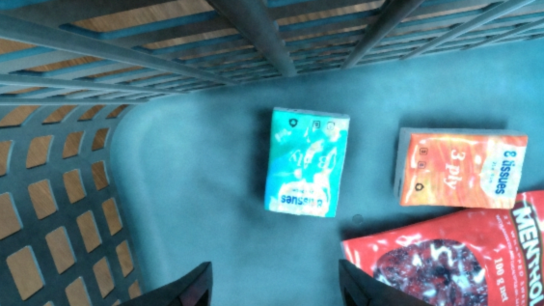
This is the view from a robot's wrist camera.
How far would I have to move to get from the orange tissue pack at [455, 173] to the teal tissue pack at [306, 180] in a straight line? No need to be exact. Answer: Approximately 10 centimeters
Can you tell how far the orange tissue pack at [455, 173] is from the camera? No need to be exact. Answer: Approximately 20 centimeters
What is the distance between the point at [529, 124] and the point at [302, 229], measured point to point? No need to be exact. Answer: Approximately 18 centimeters
Give me the range from the camera to the teal tissue pack at [306, 180]. No need to be exact. Answer: Approximately 21 centimeters
Judge whether the point at [529, 124] lies more than 50 centimeters away from the camera. Return a boolean. Answer: False
Is it the point at [94, 70] or the point at [309, 205] that's farther from the camera? Answer: The point at [309, 205]
what is distance of the point at [366, 70] to the camera
No need to be exact. Answer: Approximately 21 centimeters
Range to the point at [528, 70]? No need to be exact. Answer: Approximately 20 centimeters
